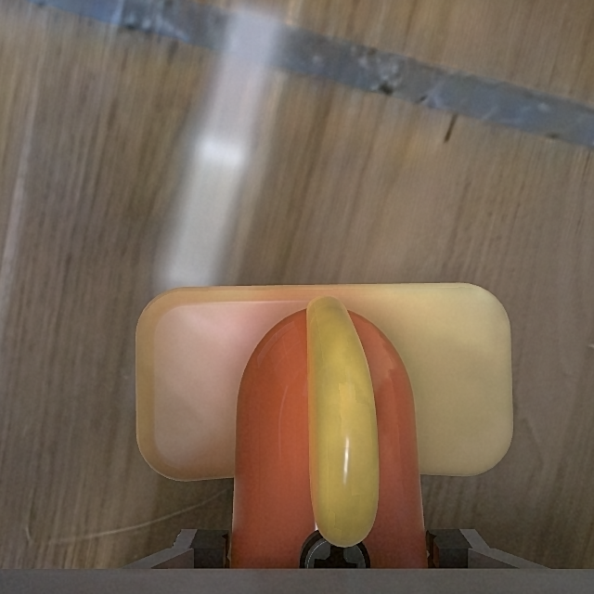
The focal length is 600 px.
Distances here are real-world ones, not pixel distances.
Any idea how far the spot at (165, 277) is from the spot at (508, 289)? Tell me briefly. Somewhere around 166 mm.
Is the spot at (345, 545) nearer the camera than the spot at (209, 515) is? (Y/N) Y
For this image, determine the depth of the spot at (276, 447). Answer in a sentence. I'd say 156 mm.
Distance of the spot at (345, 545) relative to the spot at (209, 515)? Answer in a sentence. I'd say 214 mm.
Distance between the spot at (305, 264) and the spot at (354, 66) please
Answer in a sentence. I get 95 mm.
How far into the scene is the spot at (354, 66), counting from the camera? Tell me briefly. Depth: 277 mm.
the depth at the spot at (165, 277)? Answer in a sentence. It's 289 mm away.
From where this photo was taken, how far away is the spot at (508, 289)? Answer in a sentence. Its depth is about 289 mm.
